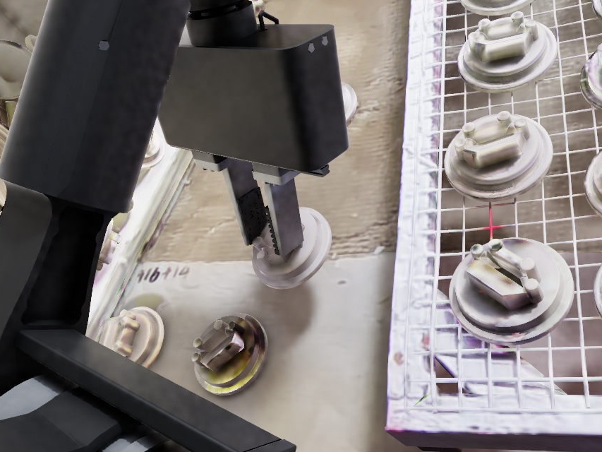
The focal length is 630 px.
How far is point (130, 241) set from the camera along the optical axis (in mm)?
589

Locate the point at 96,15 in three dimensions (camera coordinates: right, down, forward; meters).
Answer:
(-0.085, -0.087, 0.258)

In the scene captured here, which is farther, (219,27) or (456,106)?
(456,106)

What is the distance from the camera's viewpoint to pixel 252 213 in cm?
45.5

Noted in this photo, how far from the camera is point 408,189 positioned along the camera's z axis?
0.431m

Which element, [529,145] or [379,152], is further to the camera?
[379,152]

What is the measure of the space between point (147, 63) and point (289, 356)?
0.275 meters

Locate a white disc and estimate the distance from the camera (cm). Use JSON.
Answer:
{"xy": [502, 61], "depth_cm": 43.9}

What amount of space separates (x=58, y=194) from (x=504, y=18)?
1.074ft

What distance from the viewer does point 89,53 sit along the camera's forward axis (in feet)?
0.848

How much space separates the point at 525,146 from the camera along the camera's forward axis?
0.396m

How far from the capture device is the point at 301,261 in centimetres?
44.9

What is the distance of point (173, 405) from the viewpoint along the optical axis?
0.777 feet

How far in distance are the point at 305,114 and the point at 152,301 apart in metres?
0.298

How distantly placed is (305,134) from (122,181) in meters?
0.116

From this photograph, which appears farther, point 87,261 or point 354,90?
point 354,90

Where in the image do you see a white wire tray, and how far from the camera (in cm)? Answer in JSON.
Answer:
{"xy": [491, 385], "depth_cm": 33.9}

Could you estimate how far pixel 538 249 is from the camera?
35.4 cm

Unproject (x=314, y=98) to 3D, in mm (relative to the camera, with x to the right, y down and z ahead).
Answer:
(7, -70, 348)
